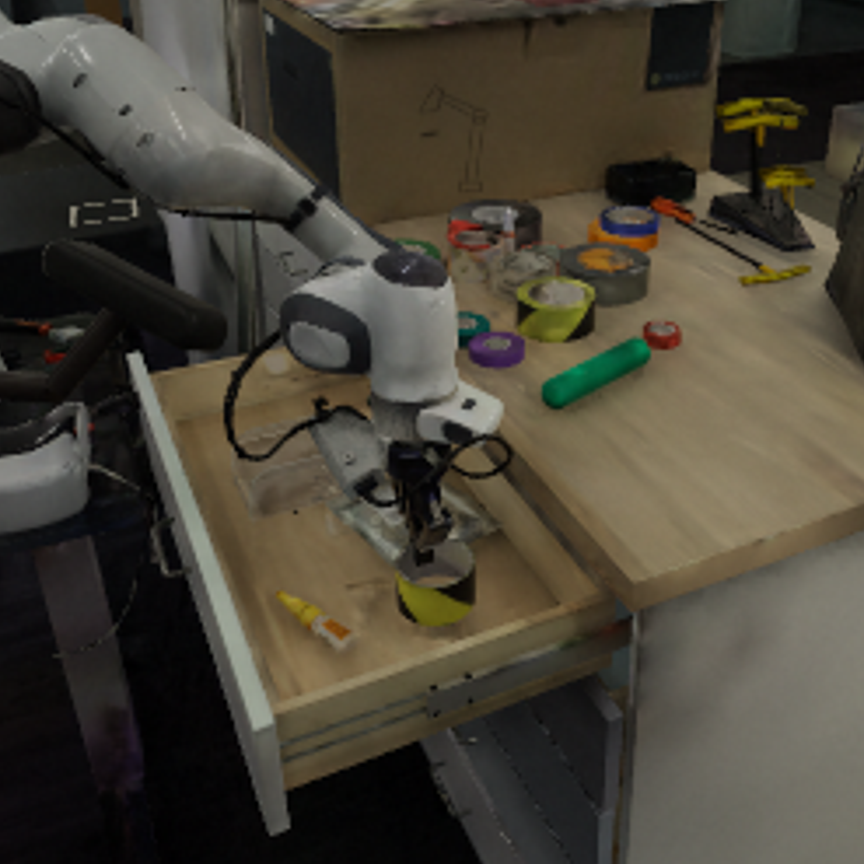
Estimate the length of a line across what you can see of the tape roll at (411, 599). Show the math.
Actual size ≈ 8.2 cm
Opposite edges: (396, 582), (474, 582)
Apparent size = 474 - 396 = 78 px
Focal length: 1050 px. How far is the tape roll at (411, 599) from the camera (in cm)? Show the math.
Depth = focal length × actual size / apparent size = 1050 × 8.2 / 78 = 110.4 cm
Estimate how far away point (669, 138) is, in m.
2.026
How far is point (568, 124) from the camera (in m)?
1.906
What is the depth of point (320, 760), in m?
0.972
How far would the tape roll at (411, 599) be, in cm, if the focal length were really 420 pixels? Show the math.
Depth = focal length × actual size / apparent size = 420 × 8.2 / 78 = 44.2 cm
